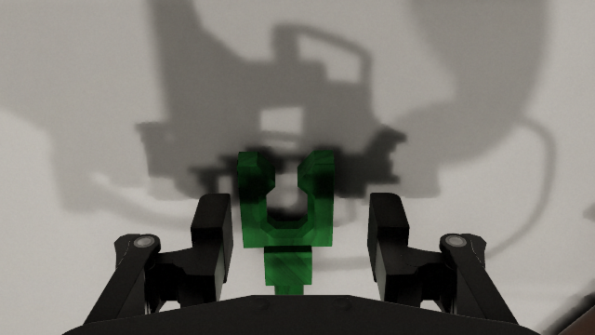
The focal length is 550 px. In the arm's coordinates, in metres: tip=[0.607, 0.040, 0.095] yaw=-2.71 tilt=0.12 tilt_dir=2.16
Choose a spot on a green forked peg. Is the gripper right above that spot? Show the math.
Green forked peg: at (310, 232)
Spot straight below the gripper: (298, 183)
Offset right in the picture ≈ 0.003 m
Offset up in the picture ≈ -0.010 m
Picture right, in the arm's axes = (cos(yaw), sin(yaw)) = (cos(-2.71), sin(-2.71)) = (-0.908, -0.418)
Picture up, in the arm's axes = (-sin(yaw), cos(yaw)) = (0.418, -0.908)
Move = offset right · picture right + offset up · picture up = 0.003 · (-0.908, -0.418) + (-0.010) · (0.418, -0.908) = (-0.007, 0.008) m
New position = tip + move = (0.607, 0.040) + (-0.007, 0.008) = (0.600, 0.048) m
Distance to move = √((-0.007)² + 0.008²) = 0.011 m
Lined up (within 0.02 m)? 0.011 < 0.02, so yes
